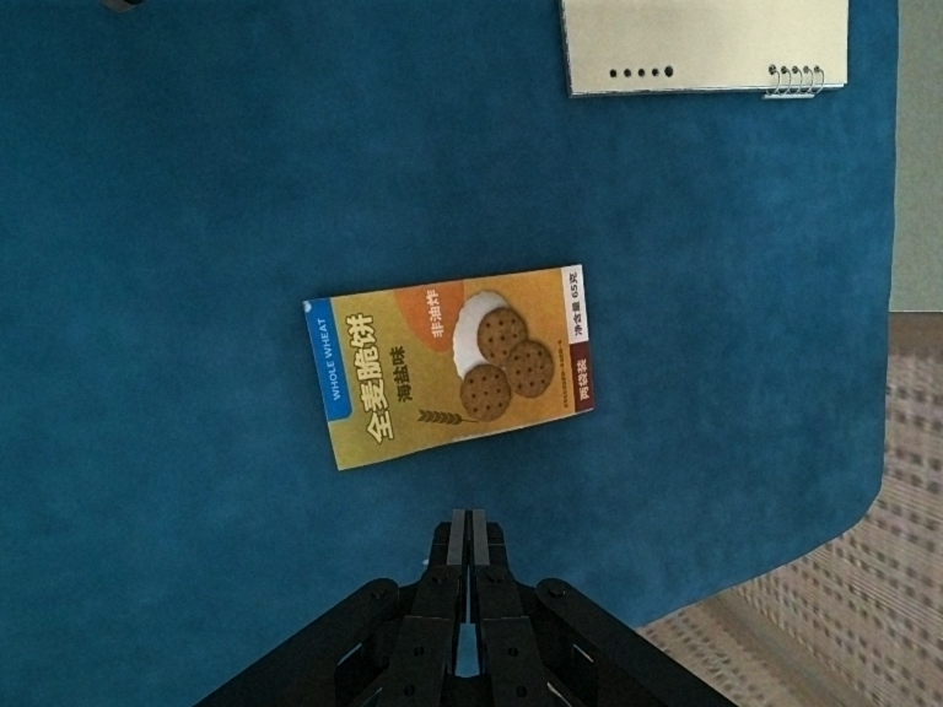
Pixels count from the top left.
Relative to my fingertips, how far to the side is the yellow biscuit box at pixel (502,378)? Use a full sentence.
The side offset from the fingertips to the yellow biscuit box works out to 19 mm right.
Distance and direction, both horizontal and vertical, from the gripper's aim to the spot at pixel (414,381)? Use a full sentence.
The horizontal and vertical correction to target the spot at pixel (414,381) is 29 mm left and 58 mm up.
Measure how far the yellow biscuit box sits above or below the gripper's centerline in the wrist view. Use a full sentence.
In the wrist camera image, the vertical offset of the yellow biscuit box from the gripper's pointing line is 57 mm up.
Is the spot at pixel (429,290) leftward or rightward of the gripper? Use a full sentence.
Measured against the claw, the spot at pixel (429,290) lies left.
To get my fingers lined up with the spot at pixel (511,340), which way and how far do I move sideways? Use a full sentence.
The horizontal offset in the image from the tool tip to the spot at pixel (511,340) is 24 mm right.
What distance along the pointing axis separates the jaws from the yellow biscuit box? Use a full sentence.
In the pointing direction, the distance still to close between the jaws and the yellow biscuit box is 60 mm.
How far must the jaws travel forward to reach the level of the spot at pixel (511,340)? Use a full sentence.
The approach depth from the fingertips to the spot at pixel (511,340) is about 61 mm.
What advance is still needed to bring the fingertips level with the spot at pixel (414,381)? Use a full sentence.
Depth-wise, along the approach, the spot at pixel (414,381) lies in front of the fingers by 48 mm.
